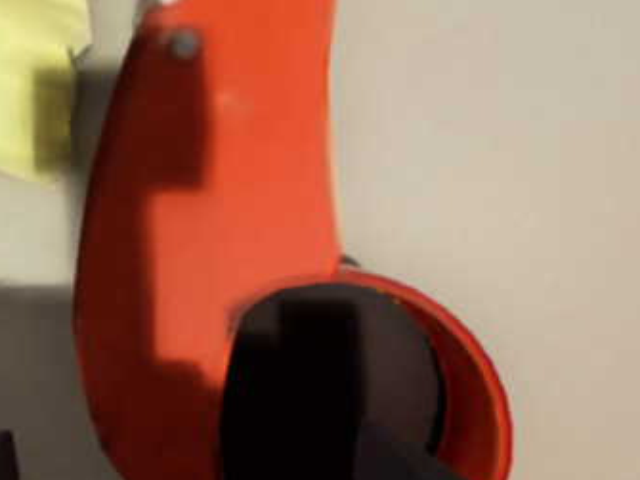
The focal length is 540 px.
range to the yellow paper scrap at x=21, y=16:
14 cm
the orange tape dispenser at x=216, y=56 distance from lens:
11 cm
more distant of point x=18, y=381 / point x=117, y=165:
point x=18, y=381
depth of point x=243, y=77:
11 cm
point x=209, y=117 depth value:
11 cm
